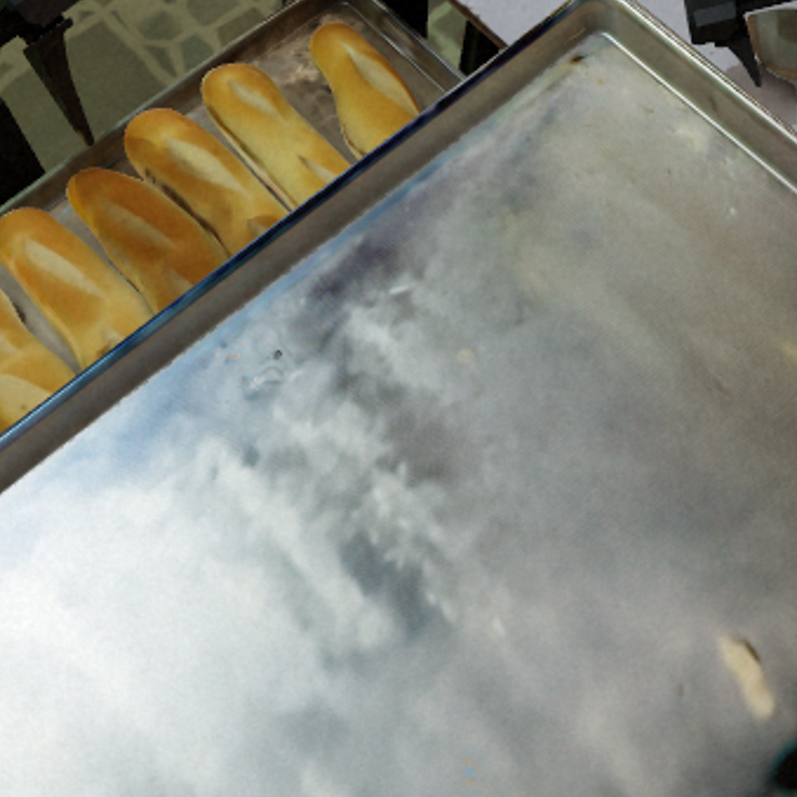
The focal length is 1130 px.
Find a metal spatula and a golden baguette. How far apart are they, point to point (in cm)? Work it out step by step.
Metal spatula: pixel (791, 43), depth ≈ 110.1 cm
Golden baguette: pixel (271, 151), depth ≈ 101.0 cm
Offset across the image ≈ 51.3 cm
Depth offset = 110.1 - 101.0 = 9.1 cm
Distance = sqrt(offset across the image^2 + depth offset^2) = sqrt(51.3^2 + 9.1^2) = 52.1 cm
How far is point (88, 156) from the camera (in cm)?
105.0
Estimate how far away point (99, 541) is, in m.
0.651
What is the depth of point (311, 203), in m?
0.696
